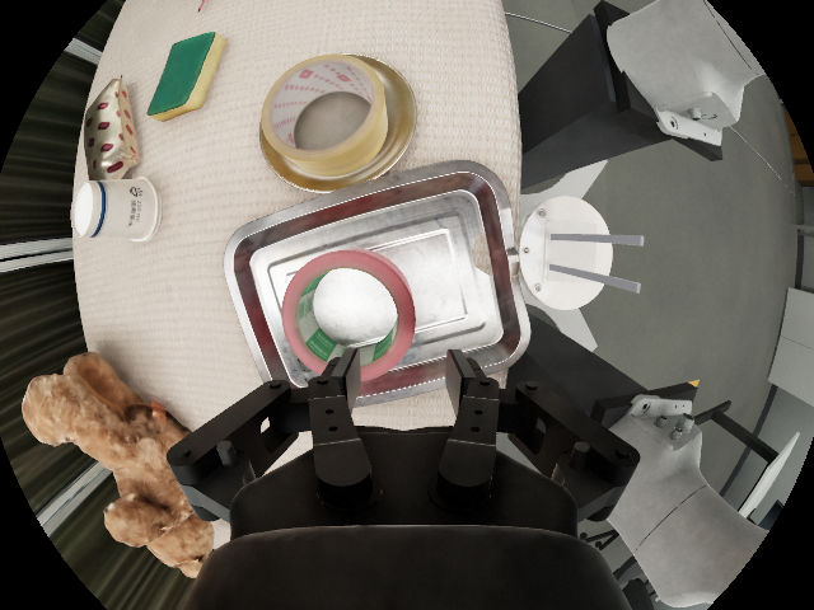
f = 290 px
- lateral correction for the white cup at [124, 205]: left
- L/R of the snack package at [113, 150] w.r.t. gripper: left
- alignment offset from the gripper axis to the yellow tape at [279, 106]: left by 9.5 centimeters / up by 17.7 centimeters
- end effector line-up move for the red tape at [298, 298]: left by 7.7 centimeters / up by 2.6 centimeters
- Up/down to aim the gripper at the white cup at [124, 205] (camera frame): up
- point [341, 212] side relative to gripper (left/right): left
